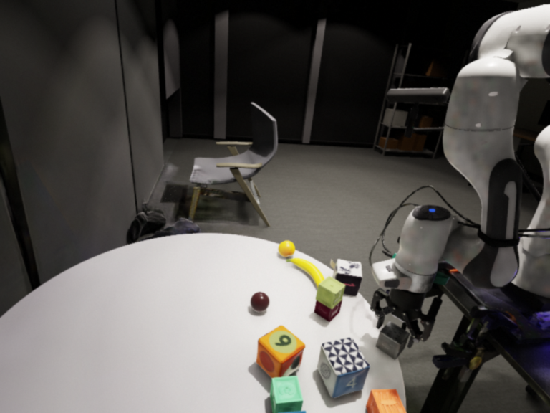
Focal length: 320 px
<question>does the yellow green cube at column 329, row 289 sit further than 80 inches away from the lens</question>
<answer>No</answer>
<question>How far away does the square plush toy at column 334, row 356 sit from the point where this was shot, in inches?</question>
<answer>27.1 inches</answer>
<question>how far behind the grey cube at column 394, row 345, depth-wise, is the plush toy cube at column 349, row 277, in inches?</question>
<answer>7.1 inches</answer>
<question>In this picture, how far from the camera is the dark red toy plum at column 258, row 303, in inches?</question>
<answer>34.4 inches</answer>
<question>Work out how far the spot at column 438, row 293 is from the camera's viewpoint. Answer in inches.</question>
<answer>36.7 inches</answer>
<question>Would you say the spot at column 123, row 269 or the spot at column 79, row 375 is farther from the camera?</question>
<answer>The spot at column 123, row 269</answer>
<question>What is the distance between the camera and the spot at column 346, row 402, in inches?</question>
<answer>26.8 inches</answer>
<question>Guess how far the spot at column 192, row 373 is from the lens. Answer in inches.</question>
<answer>28.0 inches</answer>
